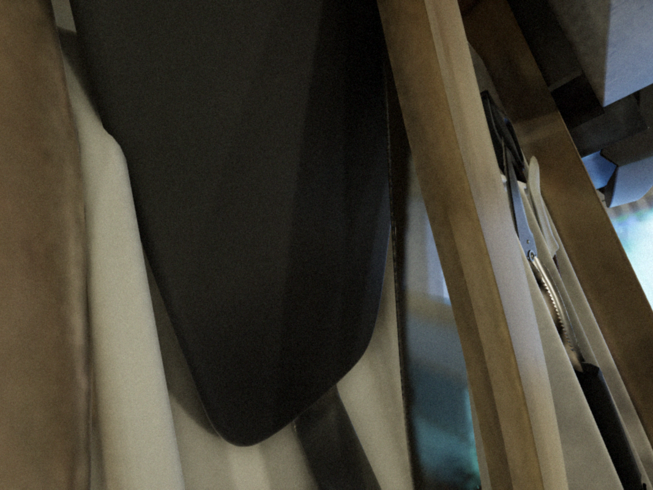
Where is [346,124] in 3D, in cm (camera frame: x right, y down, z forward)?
(0.5, -2.8, 6.5)

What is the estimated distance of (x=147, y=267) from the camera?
0.233 ft

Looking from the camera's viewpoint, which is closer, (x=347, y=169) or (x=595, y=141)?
(x=347, y=169)

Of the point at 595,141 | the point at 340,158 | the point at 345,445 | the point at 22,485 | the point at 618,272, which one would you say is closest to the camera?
the point at 22,485

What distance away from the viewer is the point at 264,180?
0.171 feet

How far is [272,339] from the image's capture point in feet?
0.21

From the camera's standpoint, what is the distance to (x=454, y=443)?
6.3 cm

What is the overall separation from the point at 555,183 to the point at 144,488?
1.261 ft

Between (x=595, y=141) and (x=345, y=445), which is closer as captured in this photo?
(x=345, y=445)

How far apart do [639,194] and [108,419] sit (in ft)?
2.10

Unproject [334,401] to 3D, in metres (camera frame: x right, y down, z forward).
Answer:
(0.003, 0.051, 0.092)

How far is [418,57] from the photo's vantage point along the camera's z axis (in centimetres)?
4.1

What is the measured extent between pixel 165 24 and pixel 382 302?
0.10 metres

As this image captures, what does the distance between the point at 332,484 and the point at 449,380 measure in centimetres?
5.0

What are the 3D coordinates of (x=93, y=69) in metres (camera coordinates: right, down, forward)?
(-0.026, -0.020, 0.032)

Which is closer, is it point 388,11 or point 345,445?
point 388,11

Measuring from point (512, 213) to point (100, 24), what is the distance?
0.741 ft

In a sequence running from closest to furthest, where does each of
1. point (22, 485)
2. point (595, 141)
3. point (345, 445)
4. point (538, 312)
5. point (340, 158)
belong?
point (22, 485) → point (340, 158) → point (345, 445) → point (538, 312) → point (595, 141)

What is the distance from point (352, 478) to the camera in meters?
0.09

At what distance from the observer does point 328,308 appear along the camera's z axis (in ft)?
0.25

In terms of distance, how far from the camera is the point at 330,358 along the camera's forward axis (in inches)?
3.27

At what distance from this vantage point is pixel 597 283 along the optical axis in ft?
0.92

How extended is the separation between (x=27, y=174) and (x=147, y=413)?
0.086 feet
